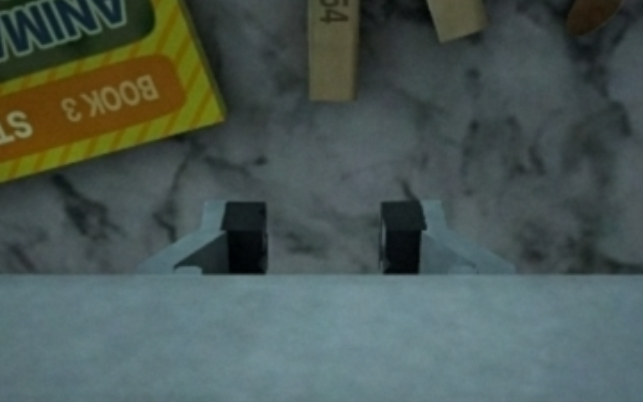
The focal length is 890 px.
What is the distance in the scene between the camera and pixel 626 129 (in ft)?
1.031

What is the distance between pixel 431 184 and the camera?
0.326 meters

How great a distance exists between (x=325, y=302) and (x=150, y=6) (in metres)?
0.158

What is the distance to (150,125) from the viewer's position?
12.02 inches

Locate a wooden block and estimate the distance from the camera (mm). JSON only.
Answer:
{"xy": [340, 65], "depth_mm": 276}

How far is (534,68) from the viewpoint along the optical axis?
303mm

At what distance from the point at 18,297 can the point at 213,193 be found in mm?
171

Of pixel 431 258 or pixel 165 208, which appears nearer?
pixel 431 258

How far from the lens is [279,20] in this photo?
0.296 meters

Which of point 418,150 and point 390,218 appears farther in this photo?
point 418,150

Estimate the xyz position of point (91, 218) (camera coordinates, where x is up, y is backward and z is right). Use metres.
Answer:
(-0.007, -0.335, -0.087)

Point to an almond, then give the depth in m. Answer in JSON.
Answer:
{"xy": [581, 24], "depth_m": 0.288}

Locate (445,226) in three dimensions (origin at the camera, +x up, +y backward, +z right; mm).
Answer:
(-6, -203, 28)

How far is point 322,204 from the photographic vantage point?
331 mm

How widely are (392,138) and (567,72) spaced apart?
6.4 cm

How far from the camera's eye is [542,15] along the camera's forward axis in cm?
29.4

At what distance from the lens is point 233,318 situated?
15.5cm

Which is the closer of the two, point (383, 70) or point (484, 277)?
point (484, 277)

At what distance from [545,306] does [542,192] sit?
0.575 feet
